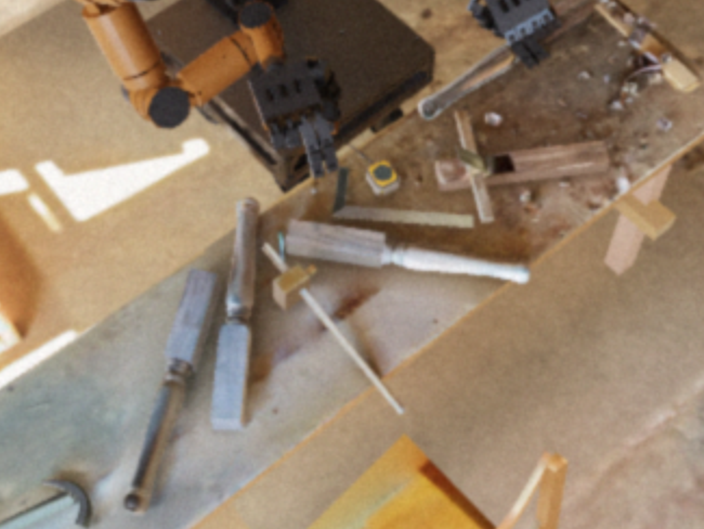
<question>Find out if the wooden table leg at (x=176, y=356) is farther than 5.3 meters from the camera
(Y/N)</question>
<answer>N.</answer>
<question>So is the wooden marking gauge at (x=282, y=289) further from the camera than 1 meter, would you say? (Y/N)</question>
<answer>Y.</answer>
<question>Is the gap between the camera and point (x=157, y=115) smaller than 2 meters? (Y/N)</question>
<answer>N.</answer>
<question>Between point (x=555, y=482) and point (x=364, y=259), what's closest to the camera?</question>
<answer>point (x=555, y=482)</answer>
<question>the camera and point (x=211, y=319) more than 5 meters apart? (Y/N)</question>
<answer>N.</answer>
